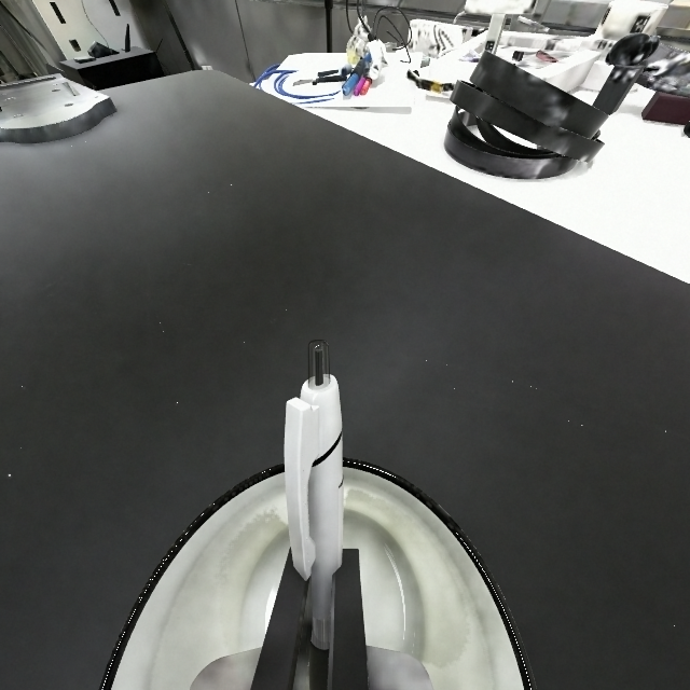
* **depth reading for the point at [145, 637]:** 6.9 cm
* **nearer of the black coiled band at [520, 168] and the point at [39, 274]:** The point at [39, 274]
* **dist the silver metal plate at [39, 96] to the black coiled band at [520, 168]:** 79.4 cm
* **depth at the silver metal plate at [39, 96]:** 48.5 cm
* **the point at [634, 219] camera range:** 34.3 cm
